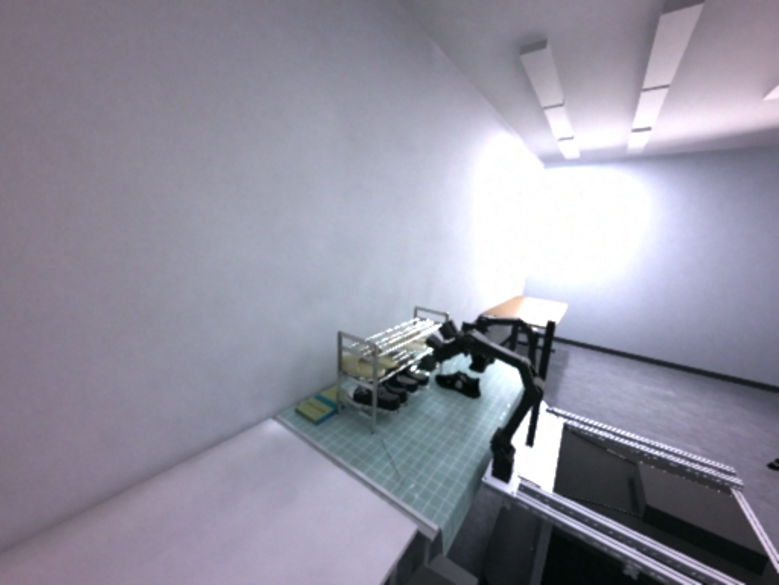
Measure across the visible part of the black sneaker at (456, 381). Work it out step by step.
Physical span ≈ 25.1 cm
Opposite edges: (436, 374), (480, 390)
Span in the image = √((480 − 436)² + (390 − 374)²) = 47 px
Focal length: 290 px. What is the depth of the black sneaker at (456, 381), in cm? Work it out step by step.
Depth = focal length × physical span / span in the image = 290 × 25.1 / 47 = 154.9 cm
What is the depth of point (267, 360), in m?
1.23
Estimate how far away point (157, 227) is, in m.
0.86
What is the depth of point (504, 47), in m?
1.79
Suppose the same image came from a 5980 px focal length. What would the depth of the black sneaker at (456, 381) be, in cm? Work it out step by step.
Depth = focal length × physical span / span in the image = 5980 × 25.1 / 47 = 3193.6 cm
